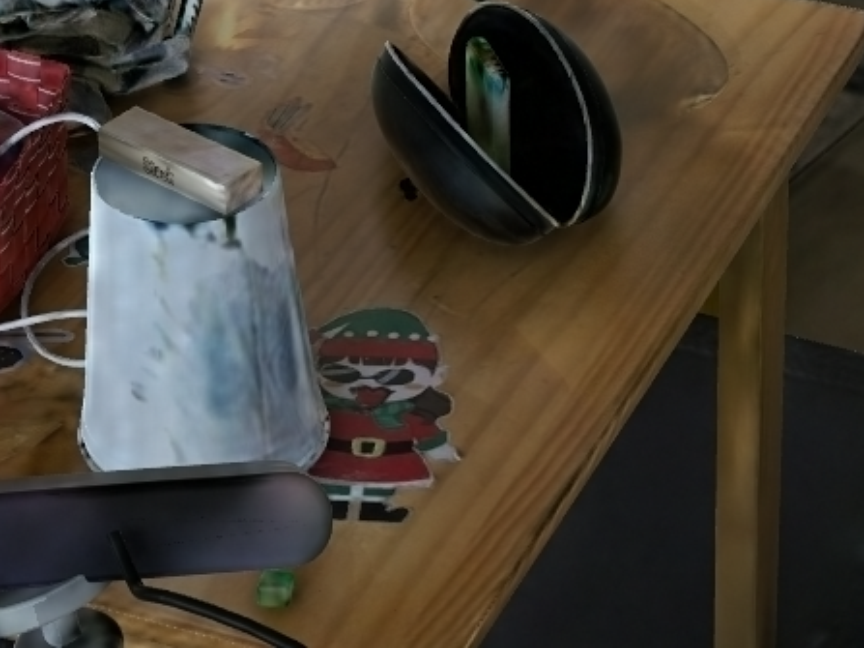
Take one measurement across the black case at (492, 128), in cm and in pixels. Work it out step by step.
Actual size ≈ 10.8 cm
Endpoints: (400, 166), (603, 83)
Size in pixels = √((603 − 400)² + (166 − 83)²) = 219 px
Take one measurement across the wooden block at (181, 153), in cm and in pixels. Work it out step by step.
Actual size ≈ 2.8 cm
Endpoints: (167, 187), (192, 131)
Size in pixels = √((192 − 167)² + (187 − 131)²) = 61 px
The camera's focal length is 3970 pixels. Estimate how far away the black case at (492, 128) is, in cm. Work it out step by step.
Depth = focal length × actual size ÷ size in pixels = 3970 × 10.8 ÷ 219 = 195.8 cm
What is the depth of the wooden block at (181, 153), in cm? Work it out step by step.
Depth = focal length × actual size ÷ size in pixels = 3970 × 2.8 ÷ 61 = 182.2 cm
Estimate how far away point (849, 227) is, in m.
3.648
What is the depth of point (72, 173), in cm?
199.2
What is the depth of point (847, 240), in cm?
362.9
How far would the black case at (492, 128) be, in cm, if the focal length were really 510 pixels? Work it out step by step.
Depth = focal length × actual size ÷ size in pixels = 510 × 10.8 ÷ 219 = 25.2 cm
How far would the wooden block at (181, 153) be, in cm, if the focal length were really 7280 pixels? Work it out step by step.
Depth = focal length × actual size ÷ size in pixels = 7280 × 2.8 ÷ 61 = 334.2 cm
